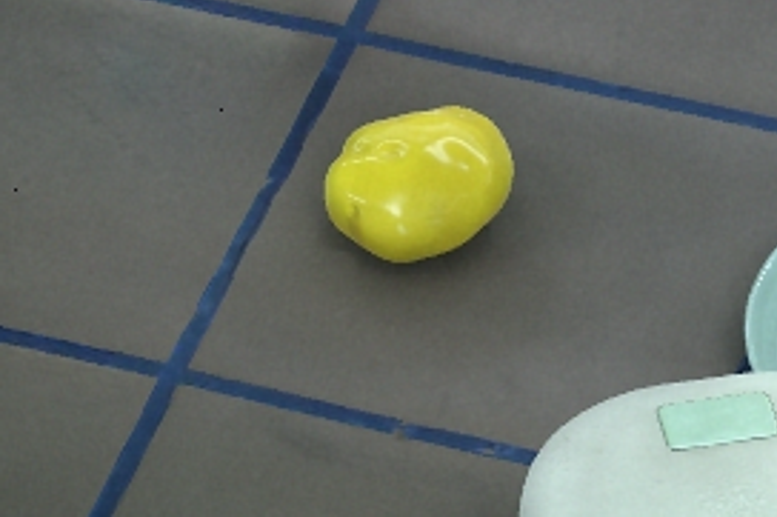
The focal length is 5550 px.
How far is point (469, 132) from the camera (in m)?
2.48
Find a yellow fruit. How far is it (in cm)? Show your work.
Pixel: (389, 212)
Edge pixels: (325, 208), (510, 162)
Size in pixels = sqrt((510 - 325)^2 + (208 - 162)^2) = 191 px
Real size: about 8.6 cm
Depth = focal length * real size / size in pixels = 5550 * 8.6 / 191 = 249.9 cm
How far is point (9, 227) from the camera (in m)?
2.49
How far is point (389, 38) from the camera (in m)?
2.59
